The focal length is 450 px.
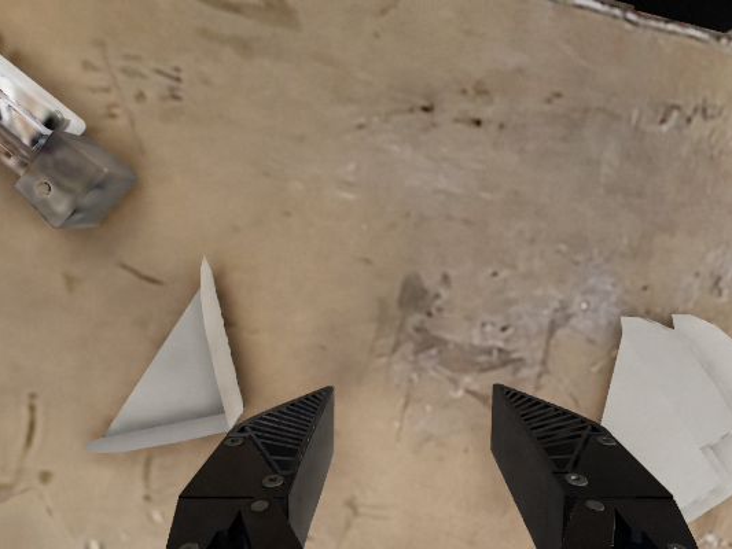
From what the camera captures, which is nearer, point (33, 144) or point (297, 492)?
point (297, 492)

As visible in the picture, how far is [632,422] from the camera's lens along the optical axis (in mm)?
194

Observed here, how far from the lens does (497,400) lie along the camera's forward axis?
0.16 metres

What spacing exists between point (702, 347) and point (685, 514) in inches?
3.13

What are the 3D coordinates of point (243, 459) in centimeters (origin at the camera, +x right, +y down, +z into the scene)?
(-3.1, 4.7, 11.8)

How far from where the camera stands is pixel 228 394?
188 millimetres

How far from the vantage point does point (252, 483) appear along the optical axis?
10.7 cm

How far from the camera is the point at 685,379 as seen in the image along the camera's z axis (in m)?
0.19

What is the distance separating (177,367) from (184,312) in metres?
0.02

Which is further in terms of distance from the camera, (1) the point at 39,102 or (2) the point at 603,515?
(1) the point at 39,102

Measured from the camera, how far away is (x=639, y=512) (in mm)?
91

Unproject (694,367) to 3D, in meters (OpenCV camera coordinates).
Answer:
(0.143, 0.040, 0.188)

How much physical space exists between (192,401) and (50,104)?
0.13 metres

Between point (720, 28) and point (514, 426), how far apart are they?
597 mm

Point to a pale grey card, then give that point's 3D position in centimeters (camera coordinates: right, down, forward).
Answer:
[208, 398], at (-6.8, 5.4, 20.0)

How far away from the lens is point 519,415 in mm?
139

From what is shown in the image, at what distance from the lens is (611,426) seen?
195 mm

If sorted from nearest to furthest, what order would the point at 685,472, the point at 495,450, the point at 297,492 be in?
the point at 297,492, the point at 495,450, the point at 685,472
